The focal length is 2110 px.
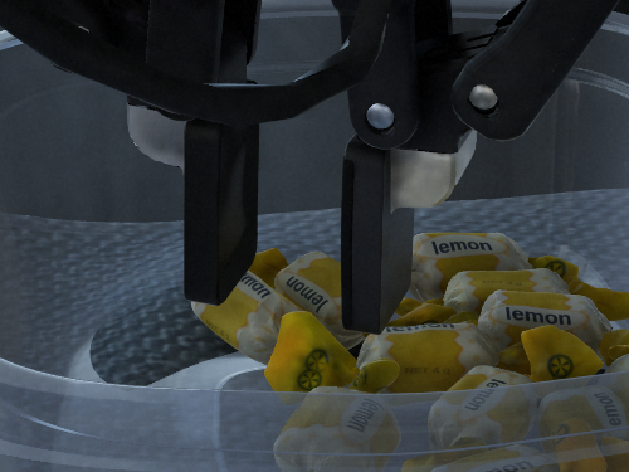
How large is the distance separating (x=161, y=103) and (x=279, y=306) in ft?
0.65

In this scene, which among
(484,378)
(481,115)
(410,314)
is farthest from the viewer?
(410,314)

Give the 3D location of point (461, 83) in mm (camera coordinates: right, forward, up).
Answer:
(24, 349, 25)

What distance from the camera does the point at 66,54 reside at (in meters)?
0.22

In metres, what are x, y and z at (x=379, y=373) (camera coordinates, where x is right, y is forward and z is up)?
(0.012, 0.401, -0.026)

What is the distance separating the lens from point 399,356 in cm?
41.0

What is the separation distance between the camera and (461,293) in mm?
436

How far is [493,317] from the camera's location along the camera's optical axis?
41.9 cm

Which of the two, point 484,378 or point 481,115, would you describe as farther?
point 484,378

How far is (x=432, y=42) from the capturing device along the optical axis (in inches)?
14.47

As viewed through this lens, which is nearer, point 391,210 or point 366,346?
point 391,210

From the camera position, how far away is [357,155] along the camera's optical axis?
0.36 m

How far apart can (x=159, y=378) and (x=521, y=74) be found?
0.12 meters

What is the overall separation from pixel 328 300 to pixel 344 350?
0.02 m

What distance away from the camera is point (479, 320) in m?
0.42

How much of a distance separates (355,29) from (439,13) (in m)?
0.12

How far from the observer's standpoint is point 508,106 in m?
0.35

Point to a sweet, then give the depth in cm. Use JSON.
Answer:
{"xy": [545, 346], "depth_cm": 40.4}
